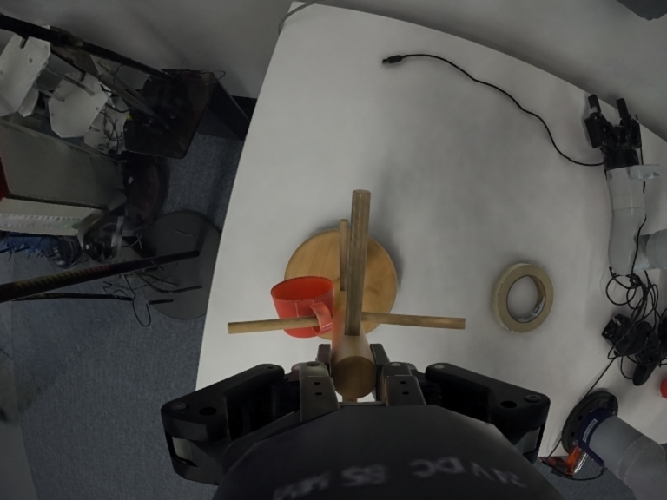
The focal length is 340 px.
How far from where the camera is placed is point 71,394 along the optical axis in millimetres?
1302

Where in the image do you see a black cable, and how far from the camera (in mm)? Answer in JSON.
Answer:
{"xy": [397, 59], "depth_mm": 506}

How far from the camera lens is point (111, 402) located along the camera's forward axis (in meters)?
1.297

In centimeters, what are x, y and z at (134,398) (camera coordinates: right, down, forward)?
(-92.7, 68.9, 129.3)

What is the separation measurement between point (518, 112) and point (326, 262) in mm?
435

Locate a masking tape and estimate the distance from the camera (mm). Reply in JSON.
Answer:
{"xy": [523, 323], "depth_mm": 500}

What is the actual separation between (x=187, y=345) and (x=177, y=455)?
1.351 metres

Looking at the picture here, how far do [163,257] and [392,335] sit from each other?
73.6cm

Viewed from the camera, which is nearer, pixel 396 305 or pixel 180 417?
pixel 180 417

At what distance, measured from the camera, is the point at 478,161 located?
520 mm

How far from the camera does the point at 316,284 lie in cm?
33.3

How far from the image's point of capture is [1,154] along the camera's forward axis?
51.9 cm

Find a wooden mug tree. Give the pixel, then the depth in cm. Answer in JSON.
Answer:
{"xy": [353, 256], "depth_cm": 16.8}

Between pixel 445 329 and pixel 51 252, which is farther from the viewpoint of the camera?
pixel 51 252

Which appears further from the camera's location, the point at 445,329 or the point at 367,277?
the point at 445,329

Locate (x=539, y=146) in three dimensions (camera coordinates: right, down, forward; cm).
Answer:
(37.1, -18.7, 51.7)

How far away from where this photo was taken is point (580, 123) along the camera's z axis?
513 millimetres

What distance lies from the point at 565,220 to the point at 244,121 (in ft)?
3.556

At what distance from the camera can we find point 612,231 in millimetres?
502

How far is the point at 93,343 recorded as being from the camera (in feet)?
4.233
